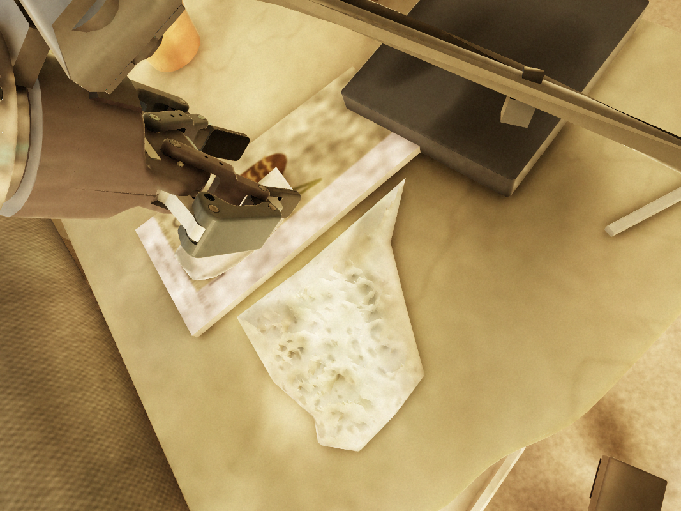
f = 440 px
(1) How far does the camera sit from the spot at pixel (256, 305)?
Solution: about 34.2 cm
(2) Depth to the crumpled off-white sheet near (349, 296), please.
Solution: about 29.8 cm
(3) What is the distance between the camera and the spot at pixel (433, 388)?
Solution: about 29.9 cm
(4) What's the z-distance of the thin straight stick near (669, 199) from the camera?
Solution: about 29.6 cm
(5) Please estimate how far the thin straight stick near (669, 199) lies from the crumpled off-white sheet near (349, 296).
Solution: about 21.6 cm
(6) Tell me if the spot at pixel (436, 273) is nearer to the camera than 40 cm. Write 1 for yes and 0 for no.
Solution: 1
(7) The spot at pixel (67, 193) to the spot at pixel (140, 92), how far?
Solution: about 11.8 cm
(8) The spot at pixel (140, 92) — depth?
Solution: about 27.3 cm
